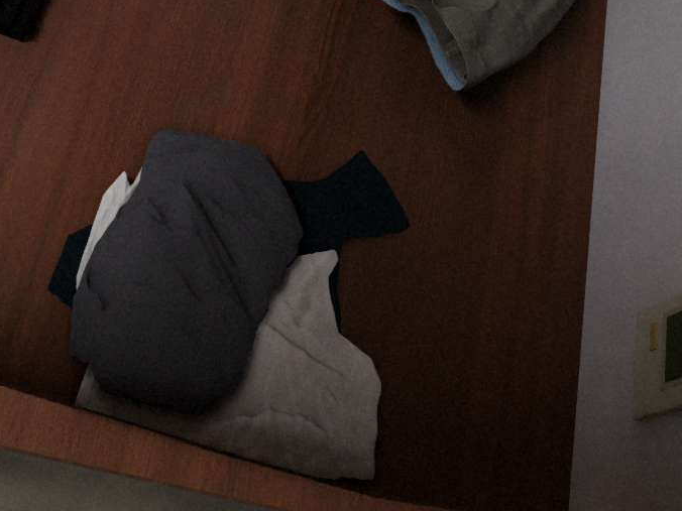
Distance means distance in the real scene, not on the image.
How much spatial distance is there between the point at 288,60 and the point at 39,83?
0.293 meters

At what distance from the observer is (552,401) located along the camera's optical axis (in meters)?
1.033

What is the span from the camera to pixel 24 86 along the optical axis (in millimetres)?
945

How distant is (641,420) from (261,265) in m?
0.447

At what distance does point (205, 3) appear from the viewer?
3.484ft

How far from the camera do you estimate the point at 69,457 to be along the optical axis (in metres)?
0.825

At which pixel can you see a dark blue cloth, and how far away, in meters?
(345, 198), 1.025 meters

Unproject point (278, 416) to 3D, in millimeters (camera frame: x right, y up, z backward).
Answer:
(-65, -169, -886)

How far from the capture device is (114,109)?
0.971 m

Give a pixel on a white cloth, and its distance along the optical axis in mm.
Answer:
[104, 220], 913 mm

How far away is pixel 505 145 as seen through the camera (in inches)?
45.22

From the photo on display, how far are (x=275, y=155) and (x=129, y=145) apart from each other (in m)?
0.167

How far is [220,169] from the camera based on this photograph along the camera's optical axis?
94.8 centimetres

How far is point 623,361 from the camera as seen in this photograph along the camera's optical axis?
38.50 inches

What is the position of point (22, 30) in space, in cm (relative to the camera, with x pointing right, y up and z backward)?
(-34.0, 24.0, -94.4)

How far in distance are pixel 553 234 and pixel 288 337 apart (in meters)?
0.411

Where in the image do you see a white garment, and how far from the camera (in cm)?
(328, 402), 91.8 cm

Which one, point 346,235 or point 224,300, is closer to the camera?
point 224,300

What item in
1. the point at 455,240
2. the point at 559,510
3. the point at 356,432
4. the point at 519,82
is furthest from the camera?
the point at 519,82

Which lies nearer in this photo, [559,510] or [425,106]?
[559,510]

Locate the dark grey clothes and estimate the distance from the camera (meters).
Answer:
[219, 270], 0.909 meters
